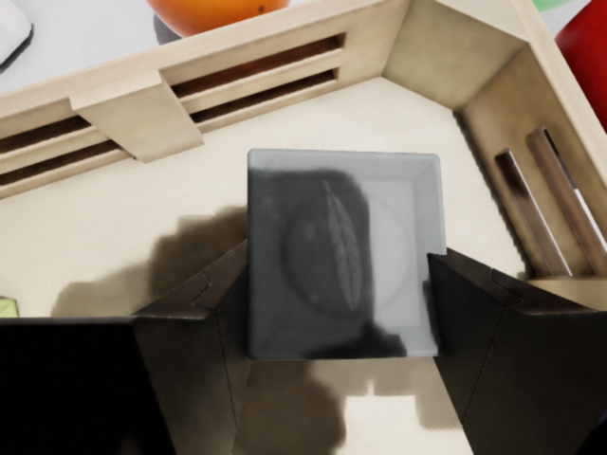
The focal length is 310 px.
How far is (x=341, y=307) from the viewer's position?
0.271 ft

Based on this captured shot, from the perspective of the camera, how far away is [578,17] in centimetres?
12.1

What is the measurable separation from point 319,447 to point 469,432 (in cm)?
7.9

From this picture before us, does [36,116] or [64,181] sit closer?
[36,116]

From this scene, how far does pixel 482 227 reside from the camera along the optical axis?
0.478ft

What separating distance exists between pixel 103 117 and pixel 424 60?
0.431 ft

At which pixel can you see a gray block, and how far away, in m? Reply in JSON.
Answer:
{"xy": [328, 288], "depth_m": 0.082}

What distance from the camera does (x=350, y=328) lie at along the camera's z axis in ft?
0.273

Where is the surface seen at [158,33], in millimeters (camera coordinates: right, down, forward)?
(-78, -105, 167)

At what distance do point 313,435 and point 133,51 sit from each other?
208mm

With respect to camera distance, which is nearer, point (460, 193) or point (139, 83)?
point (139, 83)

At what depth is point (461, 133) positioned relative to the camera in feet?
0.504

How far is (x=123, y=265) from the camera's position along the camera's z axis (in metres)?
0.141

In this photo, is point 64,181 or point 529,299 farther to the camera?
point 64,181

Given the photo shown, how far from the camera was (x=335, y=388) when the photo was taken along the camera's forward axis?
133 mm

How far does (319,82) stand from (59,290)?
153mm

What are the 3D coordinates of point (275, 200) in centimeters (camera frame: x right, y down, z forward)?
(-0.8, -0.7, 8.5)

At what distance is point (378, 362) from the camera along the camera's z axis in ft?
0.444
